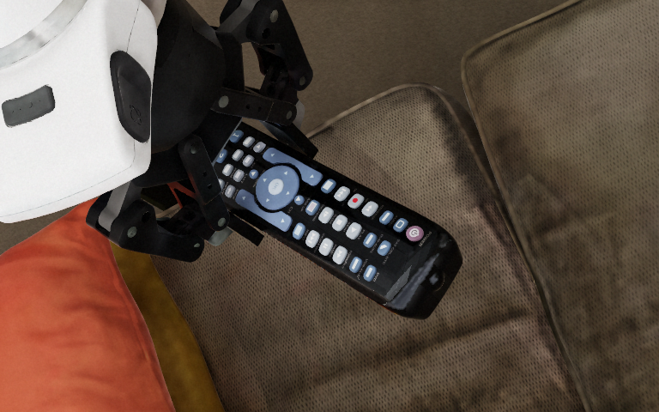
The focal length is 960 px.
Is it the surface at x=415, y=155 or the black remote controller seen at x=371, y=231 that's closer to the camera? The black remote controller seen at x=371, y=231.
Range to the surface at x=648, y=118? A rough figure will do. 74 cm.
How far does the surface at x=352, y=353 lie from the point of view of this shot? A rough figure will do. 78 cm.
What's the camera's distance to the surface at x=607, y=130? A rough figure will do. 75 cm.
